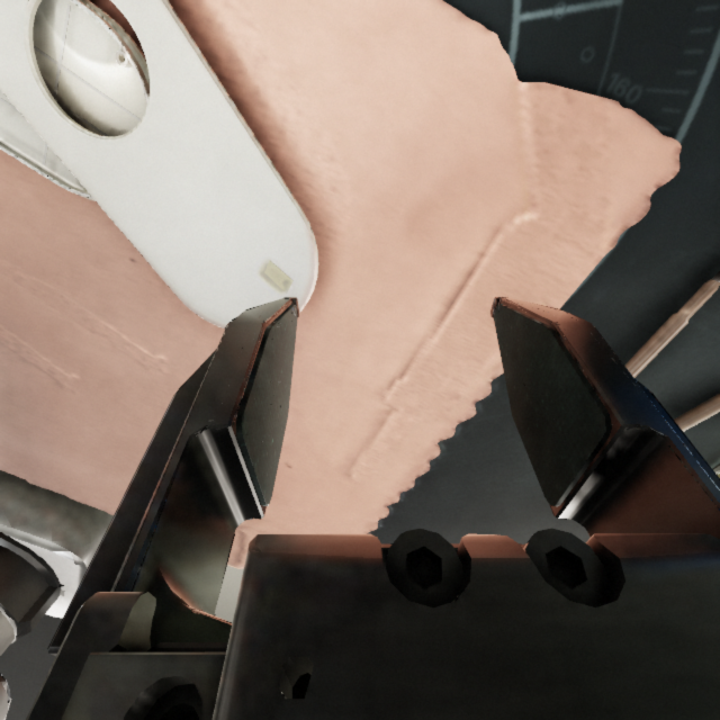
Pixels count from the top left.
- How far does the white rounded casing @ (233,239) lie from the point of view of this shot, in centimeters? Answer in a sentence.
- The white rounded casing @ (233,239) sits 12.8 cm from the camera.
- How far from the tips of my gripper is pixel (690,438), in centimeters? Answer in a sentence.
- The gap from the gripper tips to pixel (690,438) is around 14.8 cm.
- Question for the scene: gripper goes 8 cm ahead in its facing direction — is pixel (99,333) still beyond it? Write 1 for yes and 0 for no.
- 0
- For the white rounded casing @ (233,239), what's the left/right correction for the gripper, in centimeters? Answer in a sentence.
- Lining my fingers up with the white rounded casing @ (233,239) takes a sideways move of 5.2 cm to the left.
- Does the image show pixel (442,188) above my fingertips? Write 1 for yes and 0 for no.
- 1.
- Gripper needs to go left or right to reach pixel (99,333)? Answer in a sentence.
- In the photo, pixel (99,333) is found to the left of the gripper.
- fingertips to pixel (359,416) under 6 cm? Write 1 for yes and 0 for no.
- 0
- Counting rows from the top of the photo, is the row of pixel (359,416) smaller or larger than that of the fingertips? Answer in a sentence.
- The row number is larger for pixel (359,416).
